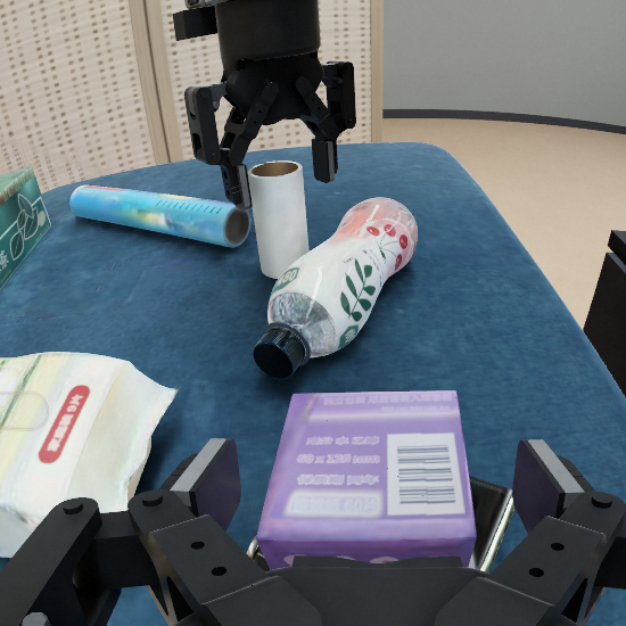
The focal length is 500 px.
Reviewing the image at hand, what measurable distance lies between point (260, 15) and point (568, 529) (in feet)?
1.13

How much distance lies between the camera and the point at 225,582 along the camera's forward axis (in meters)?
0.07

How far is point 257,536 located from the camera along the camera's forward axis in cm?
14.5

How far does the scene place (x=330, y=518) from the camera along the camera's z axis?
0.484 feet

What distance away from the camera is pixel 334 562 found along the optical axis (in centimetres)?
8.1

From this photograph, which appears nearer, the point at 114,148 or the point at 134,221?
the point at 134,221

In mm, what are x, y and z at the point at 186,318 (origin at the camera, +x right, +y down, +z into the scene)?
(-108, 2, 416)

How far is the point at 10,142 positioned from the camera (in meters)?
0.92

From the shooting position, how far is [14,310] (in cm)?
47.1

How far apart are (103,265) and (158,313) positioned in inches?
5.67

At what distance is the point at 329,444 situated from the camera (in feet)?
0.57

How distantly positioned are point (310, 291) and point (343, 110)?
0.585 feet

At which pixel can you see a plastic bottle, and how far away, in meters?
(347, 272), 0.335 meters

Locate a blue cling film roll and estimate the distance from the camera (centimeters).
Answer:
(145, 206), 54.3 centimeters

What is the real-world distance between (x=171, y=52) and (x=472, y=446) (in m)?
1.02

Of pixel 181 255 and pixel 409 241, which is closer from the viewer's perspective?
pixel 409 241

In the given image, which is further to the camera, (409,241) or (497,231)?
(497,231)

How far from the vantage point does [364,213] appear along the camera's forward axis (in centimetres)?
40.5

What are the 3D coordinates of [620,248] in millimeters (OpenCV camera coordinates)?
(322, -81, 458)
